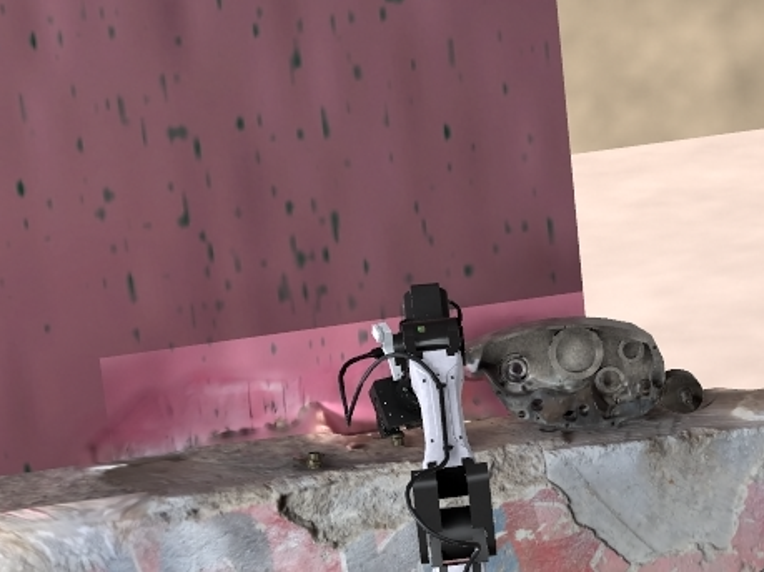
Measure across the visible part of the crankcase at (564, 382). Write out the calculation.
Real size ≈ 14.4 cm
Edges: (562, 317), (566, 428)
Size in pixels = √((566 - 562)² + (428 - 317)²) = 111 px
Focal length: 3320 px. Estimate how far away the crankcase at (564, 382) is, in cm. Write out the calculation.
Distance = focal length × real size / size in pixels = 3320 × 14.4 / 111 = 430.7 cm
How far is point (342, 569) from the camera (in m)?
4.201
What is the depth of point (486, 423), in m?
4.344
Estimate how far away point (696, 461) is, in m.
4.246
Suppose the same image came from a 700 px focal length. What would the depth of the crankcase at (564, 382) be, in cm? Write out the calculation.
Distance = focal length × real size / size in pixels = 700 × 14.4 / 111 = 90.8 cm
